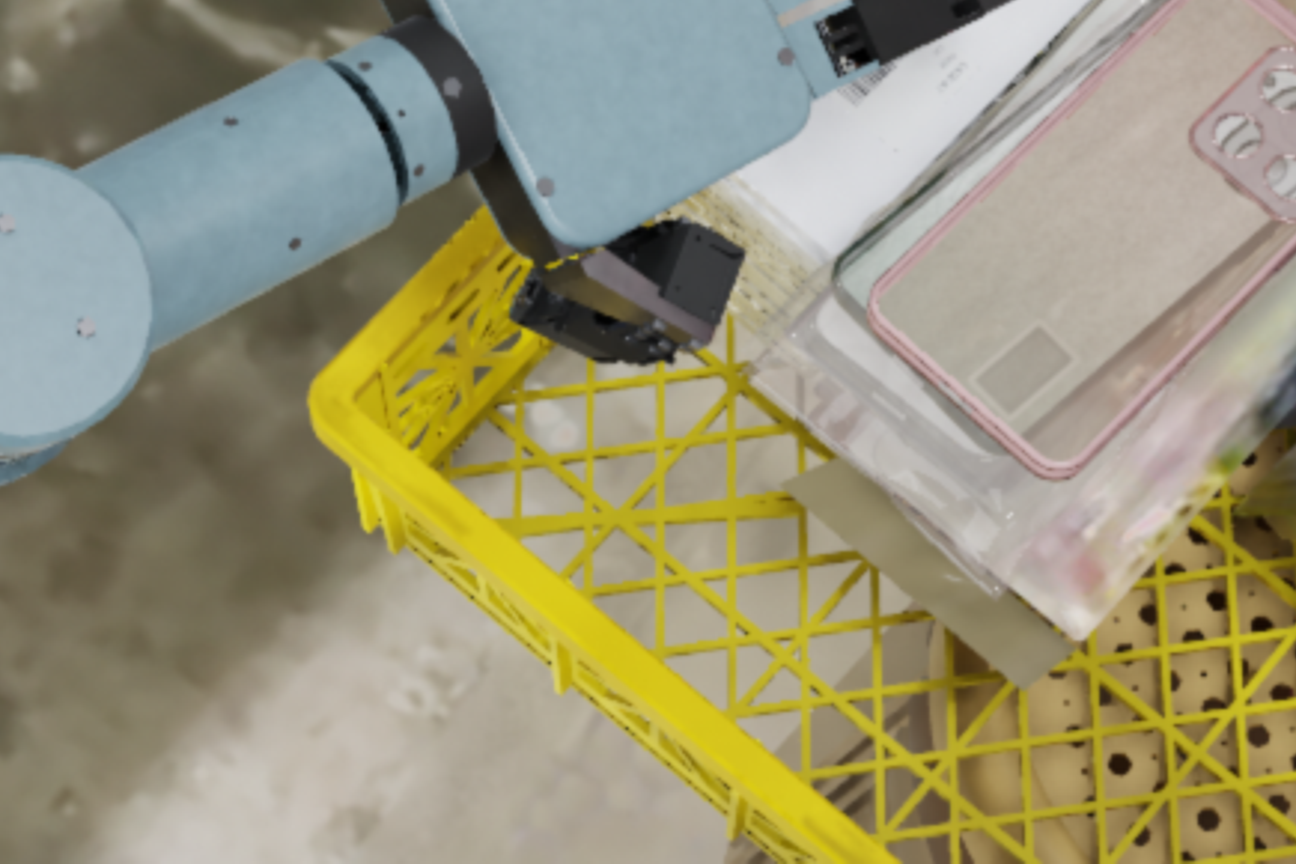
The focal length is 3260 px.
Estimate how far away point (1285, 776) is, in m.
1.054
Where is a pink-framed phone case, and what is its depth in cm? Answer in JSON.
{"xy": [1133, 207], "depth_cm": 98.5}
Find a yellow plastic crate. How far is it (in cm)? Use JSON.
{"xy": [662, 695], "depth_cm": 94.0}
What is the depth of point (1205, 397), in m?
1.030
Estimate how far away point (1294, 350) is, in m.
1.038
